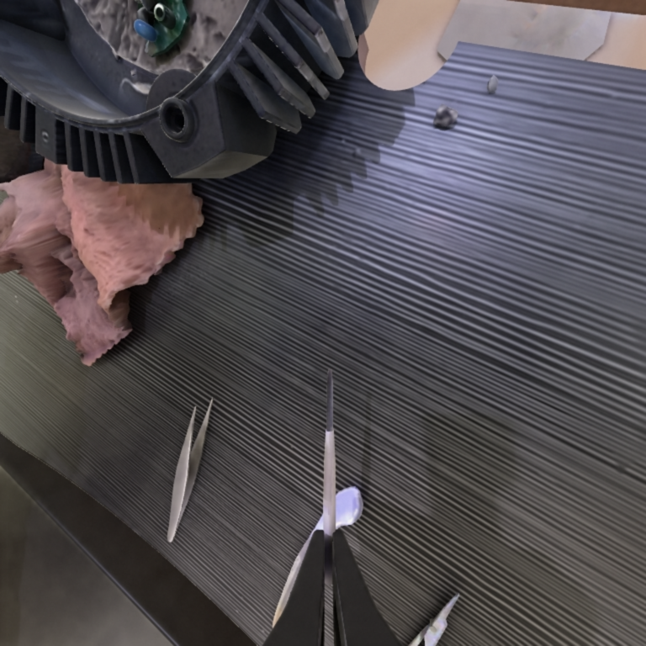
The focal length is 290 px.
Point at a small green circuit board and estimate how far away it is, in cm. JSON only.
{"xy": [155, 27], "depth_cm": 11.3}
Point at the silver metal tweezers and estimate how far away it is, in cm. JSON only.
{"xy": [183, 479], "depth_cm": 16.9}
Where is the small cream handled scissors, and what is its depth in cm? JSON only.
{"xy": [439, 627], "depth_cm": 12.8}
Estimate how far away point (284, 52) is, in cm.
7.7
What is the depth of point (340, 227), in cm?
12.6
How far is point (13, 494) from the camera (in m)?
0.270
